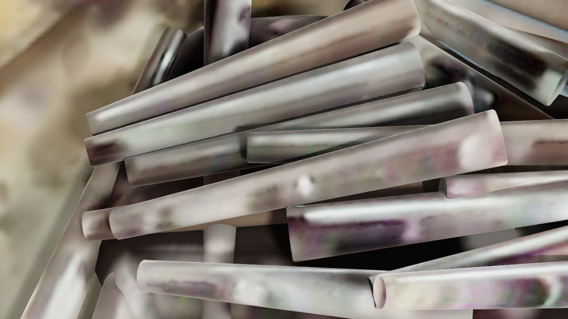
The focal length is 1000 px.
Please report the distance between the lens and the tapered rod near (289, 182). (in inches) Answer: approx. 16.2 inches
I need the actual distance from the spot at (239, 42) to the spot at (213, 48), not the on-screen one. (in inches) Answer: approx. 0.5 inches
what is distance of the spot at (135, 177) to the camera
(in inches) Answer: approx. 17.0 inches
Estimate, in the real 3D scene, the distance from the spot at (502, 260) to the spot at (535, 22). (in inches) Answer: approx. 5.9 inches
